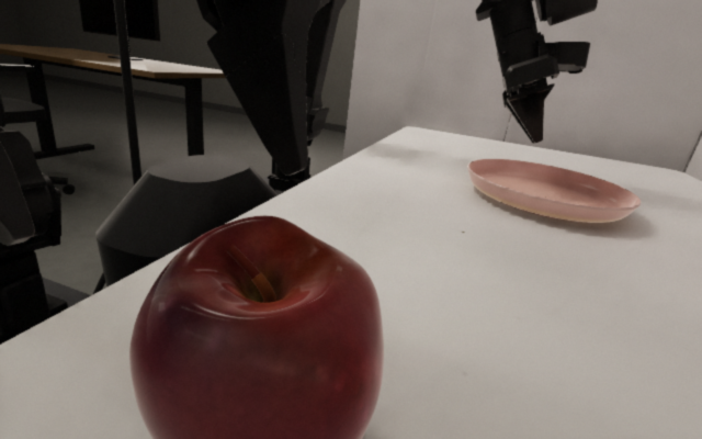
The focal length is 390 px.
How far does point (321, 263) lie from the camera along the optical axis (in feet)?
0.38

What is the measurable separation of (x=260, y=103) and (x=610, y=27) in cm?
95.6

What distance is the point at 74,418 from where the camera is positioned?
14.9 cm

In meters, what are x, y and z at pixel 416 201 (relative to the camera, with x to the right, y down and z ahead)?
(0.074, -0.021, 0.436)

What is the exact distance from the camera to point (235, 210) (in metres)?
0.50

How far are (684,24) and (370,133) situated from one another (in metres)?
0.69

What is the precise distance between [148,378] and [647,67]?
42.02 inches

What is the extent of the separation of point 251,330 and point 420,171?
50.2cm

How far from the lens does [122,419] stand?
0.15 m

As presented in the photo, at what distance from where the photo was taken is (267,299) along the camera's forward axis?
4.56 inches

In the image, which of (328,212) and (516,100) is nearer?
(328,212)

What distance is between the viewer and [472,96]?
93.4 cm

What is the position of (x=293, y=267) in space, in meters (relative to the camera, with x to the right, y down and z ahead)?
(-0.018, 0.015, 0.120)

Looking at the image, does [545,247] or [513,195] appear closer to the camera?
[545,247]

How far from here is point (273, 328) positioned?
8.8 cm

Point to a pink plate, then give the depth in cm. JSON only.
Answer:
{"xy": [565, 188], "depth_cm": 54.8}

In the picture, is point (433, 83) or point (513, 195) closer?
point (513, 195)

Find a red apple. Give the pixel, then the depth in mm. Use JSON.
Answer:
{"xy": [298, 360], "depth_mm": 87}

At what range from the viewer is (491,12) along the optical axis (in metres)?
0.56
